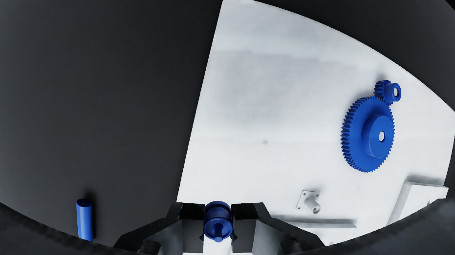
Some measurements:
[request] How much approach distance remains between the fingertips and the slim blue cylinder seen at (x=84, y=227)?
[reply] Projected onto the approach axis, the distance from the fingertips to the slim blue cylinder seen at (x=84, y=227) comes to 41 mm.
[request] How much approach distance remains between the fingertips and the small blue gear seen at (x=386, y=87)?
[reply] Projected onto the approach axis, the distance from the fingertips to the small blue gear seen at (x=386, y=87) comes to 33 mm.
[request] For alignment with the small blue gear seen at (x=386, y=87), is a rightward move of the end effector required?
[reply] yep
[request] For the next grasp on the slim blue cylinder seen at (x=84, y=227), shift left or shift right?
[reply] In the photo, the slim blue cylinder seen at (x=84, y=227) is found to the left of the gripper.
